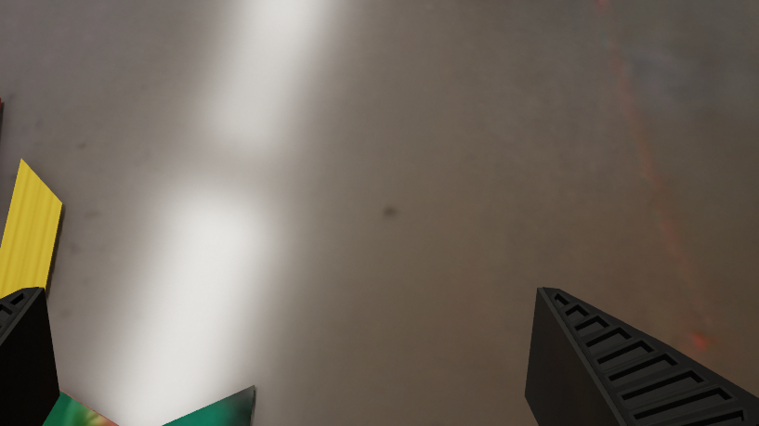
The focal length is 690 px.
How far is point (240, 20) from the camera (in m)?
0.335
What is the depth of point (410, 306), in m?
0.280
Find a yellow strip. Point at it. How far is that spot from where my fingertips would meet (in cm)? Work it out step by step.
Where the fingertips would meet: at (294, 288), depth ≈ 17.0 cm
Yellow strip: at (19, 247), depth ≈ 28.5 cm
Forward = object depth - fingertip depth = 28.5 - 17.0 = 11.5 cm
Right of the fingertips ≈ -11.8 cm
Down from the fingertips ≈ 0.4 cm
Straight-line distance = sqrt(forward^2 + right^2 + down^2) = sqrt(11.5^2 + (-11.8)^2 + 0.4^2) = 16.5 cm
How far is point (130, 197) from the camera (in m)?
0.299
